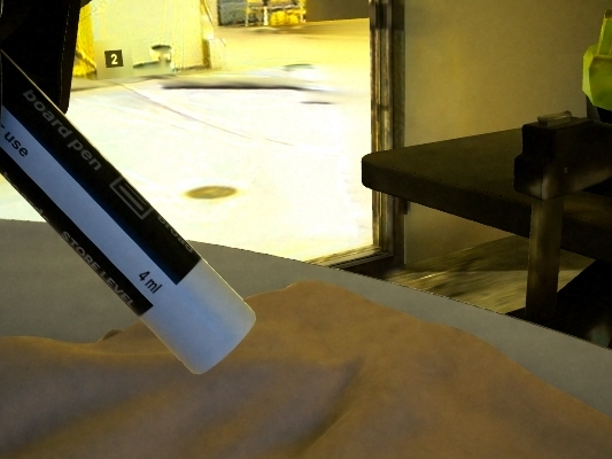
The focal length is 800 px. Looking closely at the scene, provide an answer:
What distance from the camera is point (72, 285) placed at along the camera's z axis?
38.4 cm

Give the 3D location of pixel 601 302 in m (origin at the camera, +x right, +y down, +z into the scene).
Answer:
(0.153, 0.038, 0.415)

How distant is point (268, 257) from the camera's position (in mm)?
411

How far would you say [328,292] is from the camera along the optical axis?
318mm

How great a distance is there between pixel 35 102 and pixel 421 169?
373 millimetres

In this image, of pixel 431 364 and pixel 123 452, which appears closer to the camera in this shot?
pixel 123 452

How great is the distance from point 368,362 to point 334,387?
16 millimetres

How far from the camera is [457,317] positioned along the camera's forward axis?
12.92 inches

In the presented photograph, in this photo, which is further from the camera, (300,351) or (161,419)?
(300,351)

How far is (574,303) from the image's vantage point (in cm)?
41.3

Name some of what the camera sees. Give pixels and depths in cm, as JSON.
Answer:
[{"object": "marker", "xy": [22, 154], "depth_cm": 15.6}]

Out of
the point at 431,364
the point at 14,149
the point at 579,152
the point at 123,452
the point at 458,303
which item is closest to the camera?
the point at 14,149

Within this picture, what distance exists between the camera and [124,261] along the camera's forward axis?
16.0 centimetres

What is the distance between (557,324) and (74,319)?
23.2cm

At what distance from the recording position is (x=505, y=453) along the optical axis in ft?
0.71

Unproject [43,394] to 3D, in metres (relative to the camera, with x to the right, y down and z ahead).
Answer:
(-0.078, 0.049, 0.240)

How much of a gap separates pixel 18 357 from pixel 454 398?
0.14 m

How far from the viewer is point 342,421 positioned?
0.23 meters
